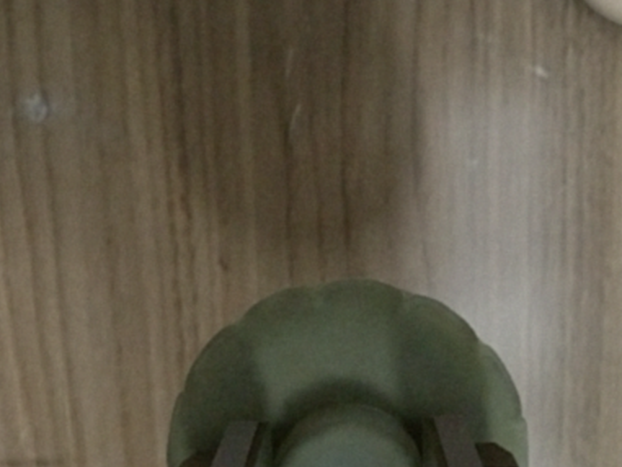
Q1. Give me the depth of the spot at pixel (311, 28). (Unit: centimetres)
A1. 23.6 centimeters

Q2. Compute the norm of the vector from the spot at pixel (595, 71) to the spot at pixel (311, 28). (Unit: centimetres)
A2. 7.8 centimeters

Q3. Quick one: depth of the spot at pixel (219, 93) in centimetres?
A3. 24.1 centimeters

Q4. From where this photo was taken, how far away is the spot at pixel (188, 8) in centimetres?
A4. 23.8 centimeters

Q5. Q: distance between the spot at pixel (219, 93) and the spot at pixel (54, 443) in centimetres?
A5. 11.2 centimeters

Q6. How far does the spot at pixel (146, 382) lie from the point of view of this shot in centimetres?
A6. 25.3 centimeters

